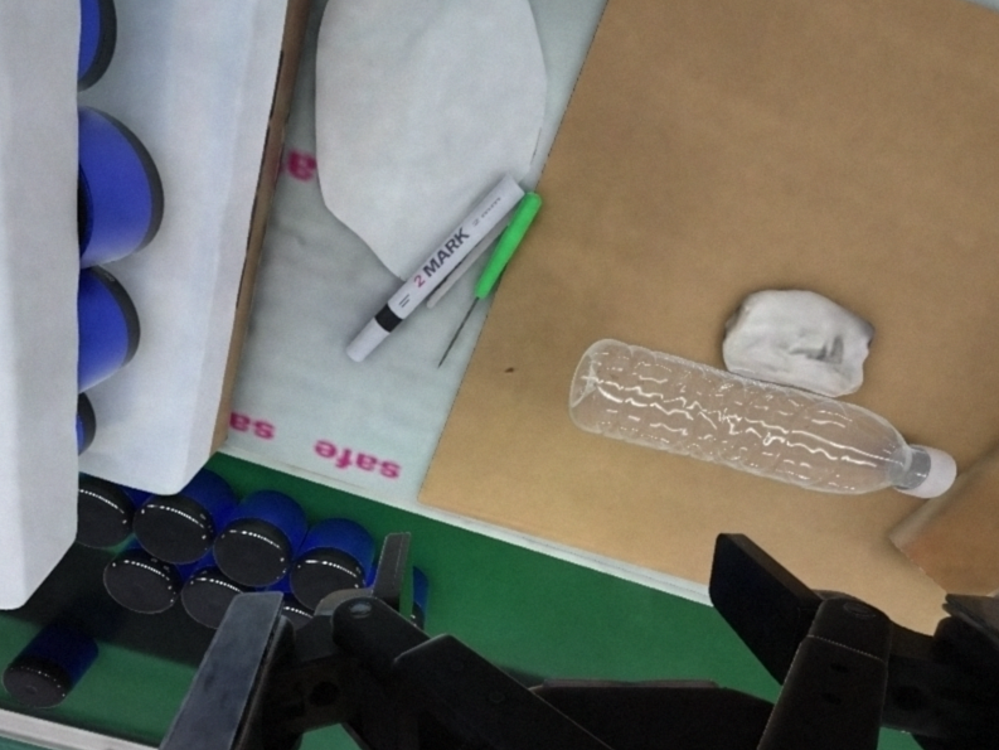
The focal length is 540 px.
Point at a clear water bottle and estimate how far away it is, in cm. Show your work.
Location: (672, 393)
Edges: (573, 378), (926, 472)
Size in pixels = √((926 - 573)² + (472 - 378)²) = 365 px
Real size ≈ 22.5 cm
Distance from the camera = focal length · real size / size in pixels = 540 · 22.5 / 365 = 33.3 cm
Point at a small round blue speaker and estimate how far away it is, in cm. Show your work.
Location: (131, 204)
Edges: (120, 122), (120, 258)
Size in pixels = 258 - 122 = 136 px
Real size ≈ 5.2 cm
Distance from the camera = focal length · real size / size in pixels = 540 · 5.2 / 136 = 20.6 cm
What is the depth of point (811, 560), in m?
0.42
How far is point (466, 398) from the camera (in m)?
0.38
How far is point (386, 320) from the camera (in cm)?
34.4
